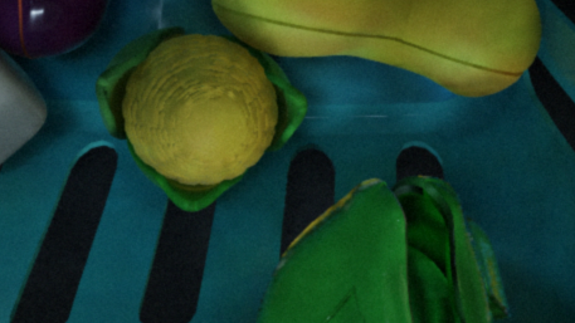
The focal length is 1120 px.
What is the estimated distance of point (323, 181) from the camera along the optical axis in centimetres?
34.9

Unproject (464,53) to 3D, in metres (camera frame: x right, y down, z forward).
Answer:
(0.046, -0.028, 0.285)

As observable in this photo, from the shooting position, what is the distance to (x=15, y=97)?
11.85 inches

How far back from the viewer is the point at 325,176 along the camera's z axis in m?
0.348

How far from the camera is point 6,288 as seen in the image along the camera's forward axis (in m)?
0.290

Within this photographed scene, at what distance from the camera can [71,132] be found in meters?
0.341

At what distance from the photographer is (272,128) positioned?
28.4 cm

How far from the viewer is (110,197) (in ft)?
1.046

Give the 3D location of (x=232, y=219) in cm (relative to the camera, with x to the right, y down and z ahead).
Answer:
(-1.5, 1.6, 31.0)

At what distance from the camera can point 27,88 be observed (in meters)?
0.306

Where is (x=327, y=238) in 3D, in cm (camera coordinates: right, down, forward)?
(0.5, 0.9, 13.8)

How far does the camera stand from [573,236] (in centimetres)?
27.0
